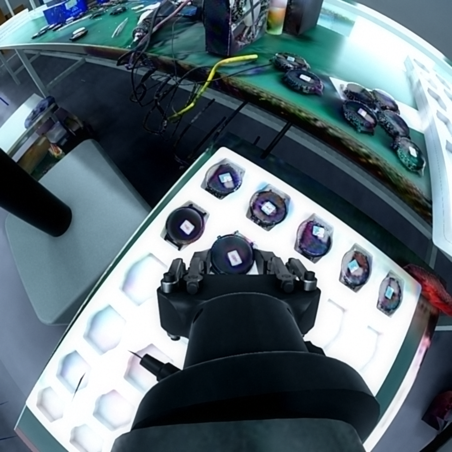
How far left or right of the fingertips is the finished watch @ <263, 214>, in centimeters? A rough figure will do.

4 centimeters to the right.

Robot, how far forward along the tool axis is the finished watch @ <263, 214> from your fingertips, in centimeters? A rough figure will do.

3 centimeters.

